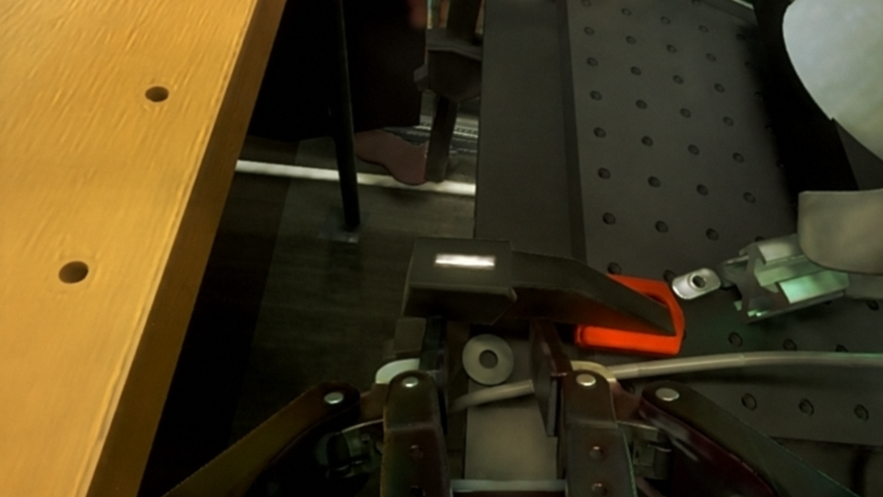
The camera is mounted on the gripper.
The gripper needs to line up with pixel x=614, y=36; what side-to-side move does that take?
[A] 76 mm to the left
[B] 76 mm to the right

B

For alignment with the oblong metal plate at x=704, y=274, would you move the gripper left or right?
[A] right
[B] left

A

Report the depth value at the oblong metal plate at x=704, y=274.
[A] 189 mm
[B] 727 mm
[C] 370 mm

A

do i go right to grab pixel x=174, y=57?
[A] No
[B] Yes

A

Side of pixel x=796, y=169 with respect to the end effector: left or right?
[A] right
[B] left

A

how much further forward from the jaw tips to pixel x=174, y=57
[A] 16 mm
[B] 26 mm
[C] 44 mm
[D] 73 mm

D

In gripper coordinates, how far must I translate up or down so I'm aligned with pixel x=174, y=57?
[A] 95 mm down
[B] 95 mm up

B

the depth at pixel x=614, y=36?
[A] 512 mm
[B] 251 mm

B

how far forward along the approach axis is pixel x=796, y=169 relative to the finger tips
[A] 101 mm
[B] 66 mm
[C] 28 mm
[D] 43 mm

A

